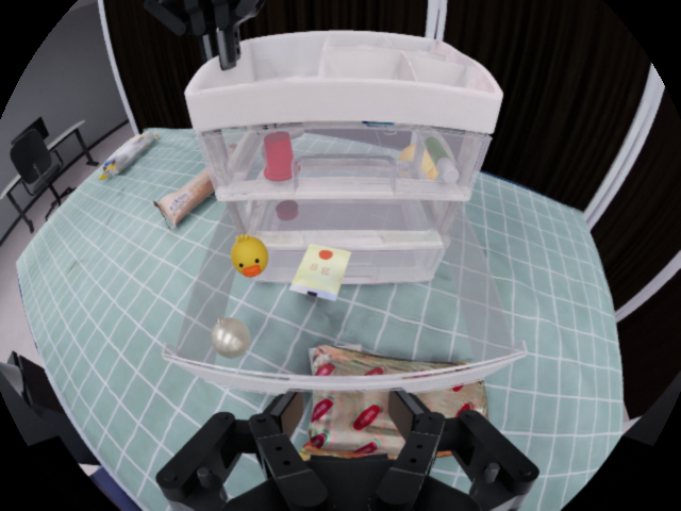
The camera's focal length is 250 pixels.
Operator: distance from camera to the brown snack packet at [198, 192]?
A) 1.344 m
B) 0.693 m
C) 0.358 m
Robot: C) 0.358 m
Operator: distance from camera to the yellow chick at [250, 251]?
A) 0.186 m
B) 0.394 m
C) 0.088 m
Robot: A) 0.186 m
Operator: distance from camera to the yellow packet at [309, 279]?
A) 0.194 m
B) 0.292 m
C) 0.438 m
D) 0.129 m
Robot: A) 0.194 m
